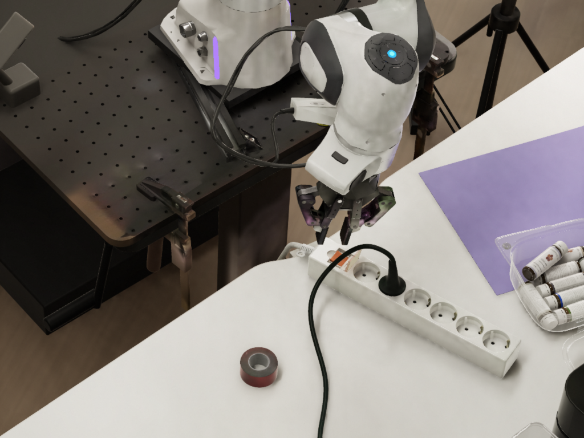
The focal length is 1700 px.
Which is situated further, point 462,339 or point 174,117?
point 174,117

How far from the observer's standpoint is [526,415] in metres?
2.311

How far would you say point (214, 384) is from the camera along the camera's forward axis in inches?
91.48

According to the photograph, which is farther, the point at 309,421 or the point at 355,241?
the point at 355,241

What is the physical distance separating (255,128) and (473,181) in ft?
1.120

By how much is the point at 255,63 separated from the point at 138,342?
89.1 cm

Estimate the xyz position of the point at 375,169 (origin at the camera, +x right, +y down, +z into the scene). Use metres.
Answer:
(0.106, -0.063, 2.163)

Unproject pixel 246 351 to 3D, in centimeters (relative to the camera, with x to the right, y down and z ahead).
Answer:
(-6.2, 18.1, 233.2)

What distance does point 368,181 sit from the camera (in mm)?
2195

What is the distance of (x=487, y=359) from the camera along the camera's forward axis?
2.338 meters

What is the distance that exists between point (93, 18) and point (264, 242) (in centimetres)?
46.1

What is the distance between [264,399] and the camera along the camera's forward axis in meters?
2.310

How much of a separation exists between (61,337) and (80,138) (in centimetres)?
80.9

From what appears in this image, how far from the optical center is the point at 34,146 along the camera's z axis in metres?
2.556

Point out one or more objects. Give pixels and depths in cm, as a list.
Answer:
- white power strip (476, 331): 237.1 cm
- black plug (393, 282): 237.5 cm
- small white bottle (549, 258): 243.5 cm

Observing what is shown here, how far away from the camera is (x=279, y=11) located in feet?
8.323

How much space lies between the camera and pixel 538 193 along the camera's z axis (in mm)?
2585

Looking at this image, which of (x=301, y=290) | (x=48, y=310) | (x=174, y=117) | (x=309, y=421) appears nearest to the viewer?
(x=309, y=421)
